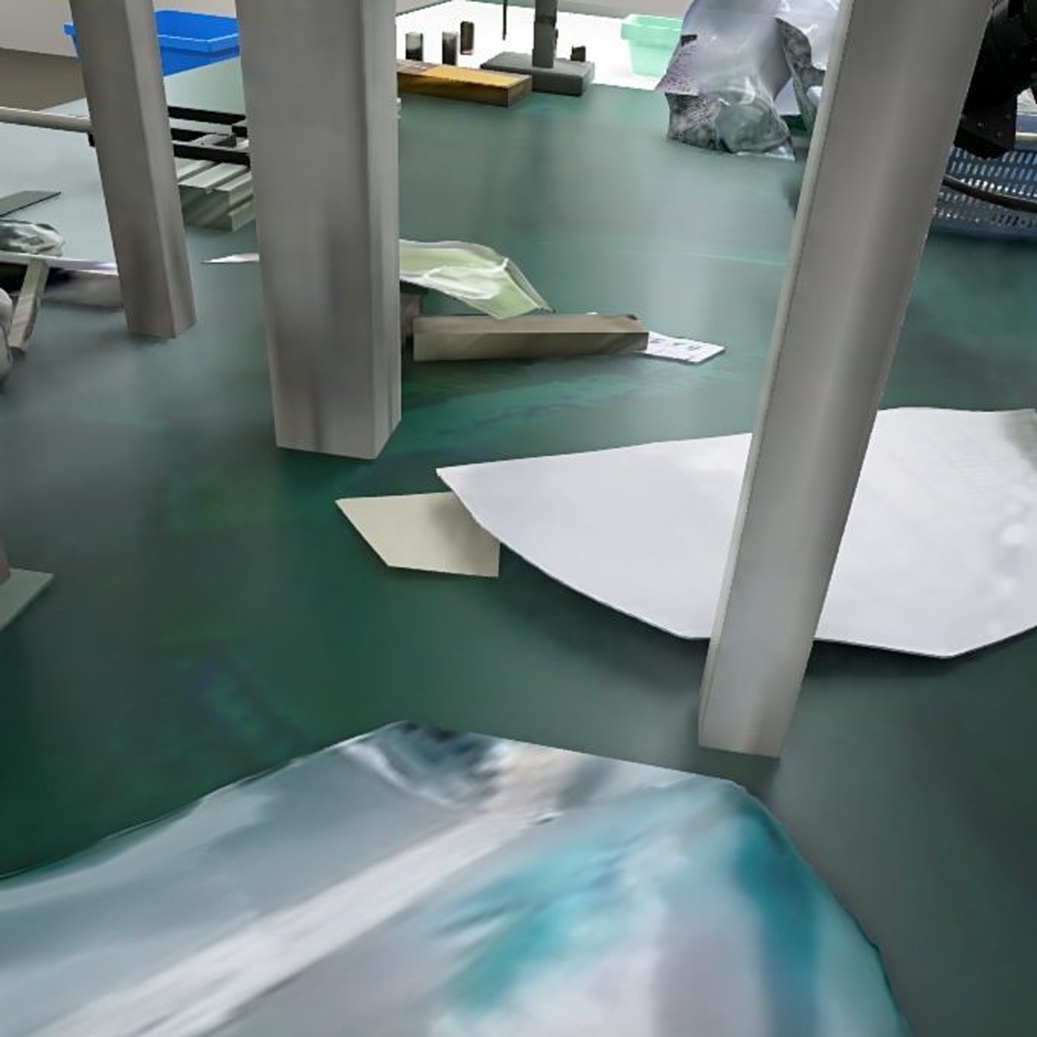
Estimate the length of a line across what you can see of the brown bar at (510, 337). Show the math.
Actual size ~ 15.1 cm
Endpoints: (413, 337), (648, 337)
Apparent size = 648 - 413 = 235 px
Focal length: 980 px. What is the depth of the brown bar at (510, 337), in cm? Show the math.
Distance from the camera = focal length * actual size / apparent size = 980 * 15.1 / 235 = 63.0 cm
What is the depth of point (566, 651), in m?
0.376
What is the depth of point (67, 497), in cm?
43.2
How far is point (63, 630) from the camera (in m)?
0.358
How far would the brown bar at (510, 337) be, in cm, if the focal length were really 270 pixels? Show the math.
Distance from the camera = focal length * actual size / apparent size = 270 * 15.1 / 235 = 17.3 cm
